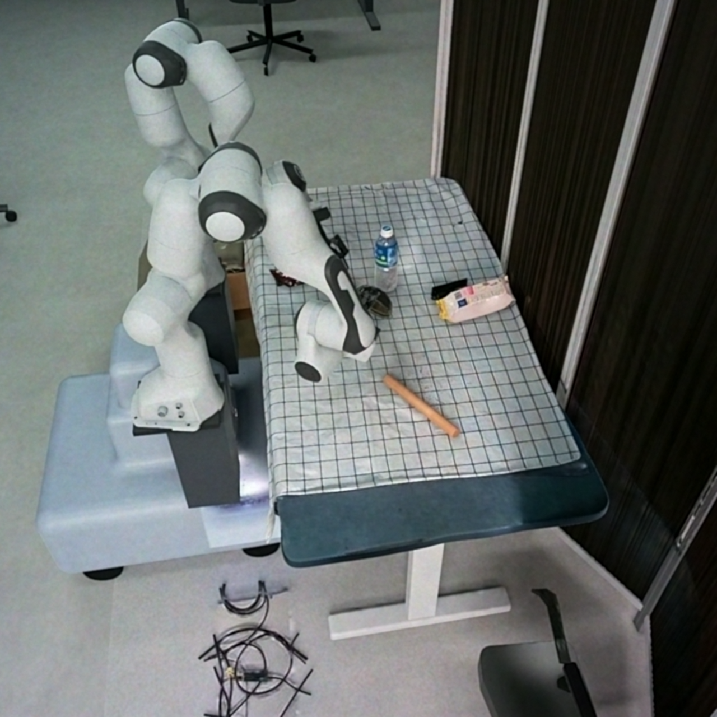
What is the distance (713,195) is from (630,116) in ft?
0.756

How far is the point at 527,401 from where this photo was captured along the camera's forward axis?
71.73 inches

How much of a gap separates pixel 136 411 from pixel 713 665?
54.84 inches

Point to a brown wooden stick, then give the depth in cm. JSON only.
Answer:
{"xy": [454, 431], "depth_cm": 172.7}

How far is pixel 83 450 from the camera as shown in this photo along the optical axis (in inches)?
85.02

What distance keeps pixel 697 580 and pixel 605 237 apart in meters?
0.824

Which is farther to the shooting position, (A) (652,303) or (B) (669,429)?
(B) (669,429)

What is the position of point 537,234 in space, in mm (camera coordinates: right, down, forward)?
(492, -340, 2042)

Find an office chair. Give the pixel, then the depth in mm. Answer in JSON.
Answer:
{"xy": [562, 688], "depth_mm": 1527}

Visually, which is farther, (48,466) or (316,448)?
(48,466)

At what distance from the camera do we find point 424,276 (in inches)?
86.01

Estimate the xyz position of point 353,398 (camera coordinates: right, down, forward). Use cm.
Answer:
(-1.3, 9.9, 183.9)

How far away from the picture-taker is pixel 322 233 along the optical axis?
76.44 inches

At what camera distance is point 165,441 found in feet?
6.796

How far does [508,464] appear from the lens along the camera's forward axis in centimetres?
168.4

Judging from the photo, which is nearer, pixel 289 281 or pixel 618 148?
pixel 618 148

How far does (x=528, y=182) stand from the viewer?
205.2 cm

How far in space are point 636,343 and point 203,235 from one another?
993 millimetres

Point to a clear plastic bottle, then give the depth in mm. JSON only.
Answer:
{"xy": [382, 272], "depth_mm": 2084}

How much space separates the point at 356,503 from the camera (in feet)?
5.312
